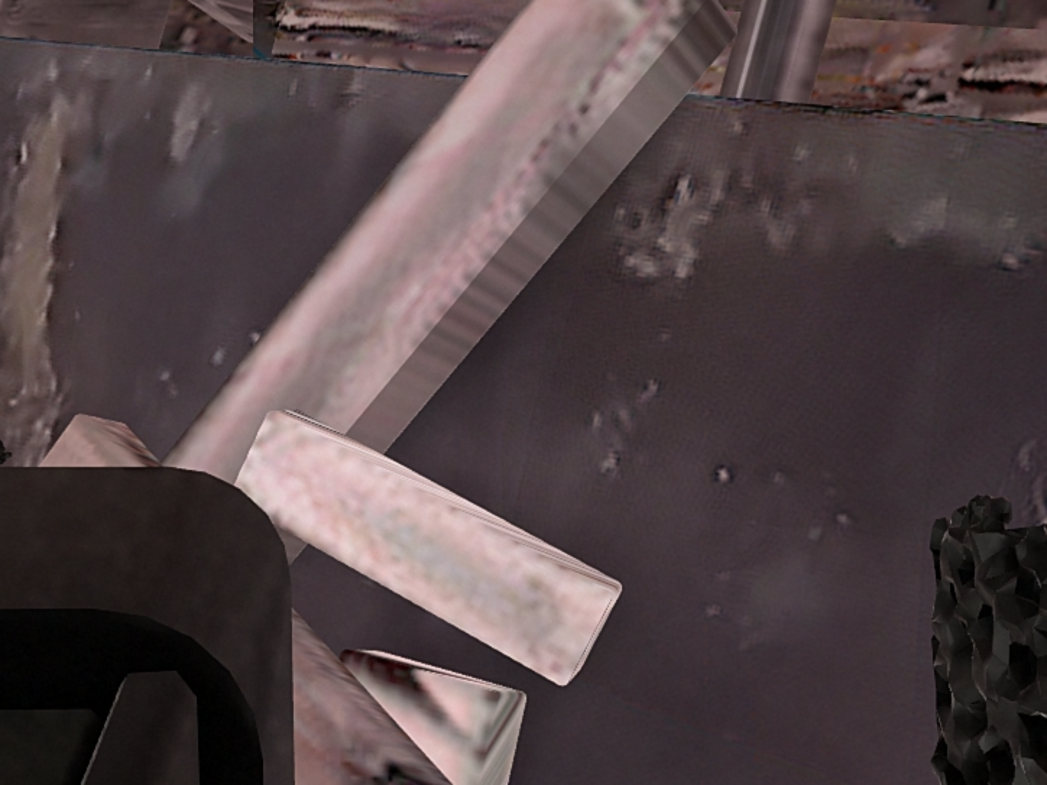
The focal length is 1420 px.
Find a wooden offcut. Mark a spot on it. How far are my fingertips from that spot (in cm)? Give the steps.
Where the fingertips would meet: pixel (339, 618), depth ≈ 11.0 cm
Wooden offcut: pixel (378, 499), depth ≈ 40.9 cm
Forward = object depth − fingertip depth = 40.9 − 11.0 = 29.9 cm
Right of the fingertips ≈ 0.3 cm
Down from the fingertips ≈ 0.4 cm
Straight-line distance = √(forward² + right² + down²) = √(29.9² + 0.3² + 0.4²) = 29.9 cm
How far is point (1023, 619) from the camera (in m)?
0.093
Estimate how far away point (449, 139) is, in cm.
43.5
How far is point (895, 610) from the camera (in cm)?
37.7
